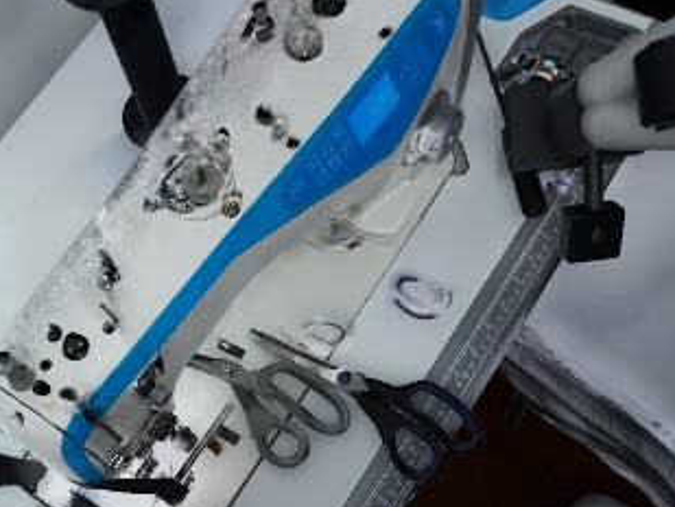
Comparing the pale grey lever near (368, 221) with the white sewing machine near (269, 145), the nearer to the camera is the white sewing machine.
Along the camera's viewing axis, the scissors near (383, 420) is 0.719 m out.
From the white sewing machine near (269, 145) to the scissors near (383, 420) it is 0.258 m.
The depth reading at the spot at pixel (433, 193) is 0.825 m.
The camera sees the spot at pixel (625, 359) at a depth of 0.895 m.
